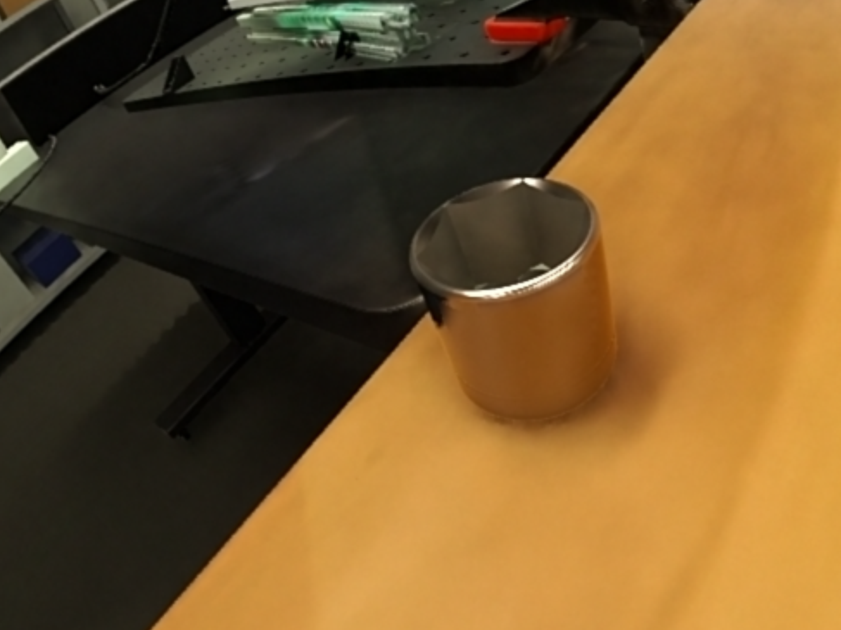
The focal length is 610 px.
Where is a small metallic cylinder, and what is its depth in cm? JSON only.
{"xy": [512, 297], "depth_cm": 7.3}
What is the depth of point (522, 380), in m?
0.08
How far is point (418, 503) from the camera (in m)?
0.09
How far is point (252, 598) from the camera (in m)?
0.09
